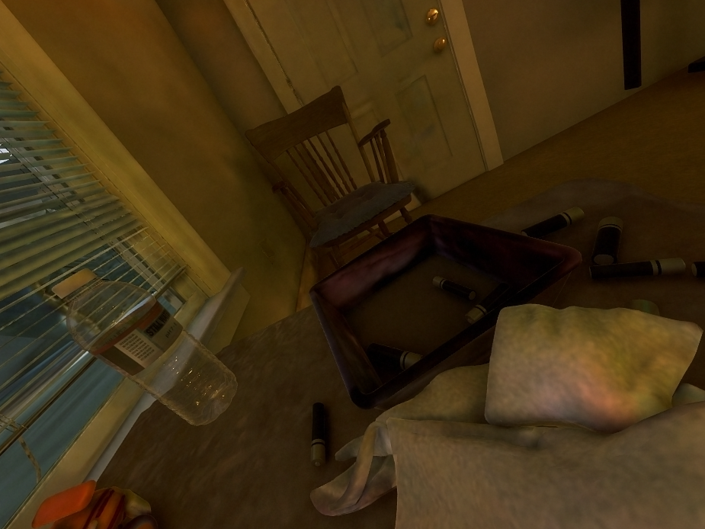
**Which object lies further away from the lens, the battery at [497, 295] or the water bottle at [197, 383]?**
The water bottle

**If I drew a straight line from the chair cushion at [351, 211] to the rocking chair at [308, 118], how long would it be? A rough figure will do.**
0.56 m

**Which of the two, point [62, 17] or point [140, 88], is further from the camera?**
Point [140, 88]

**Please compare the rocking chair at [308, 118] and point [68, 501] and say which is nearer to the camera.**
Point [68, 501]

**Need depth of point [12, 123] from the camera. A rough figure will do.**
0.44 m

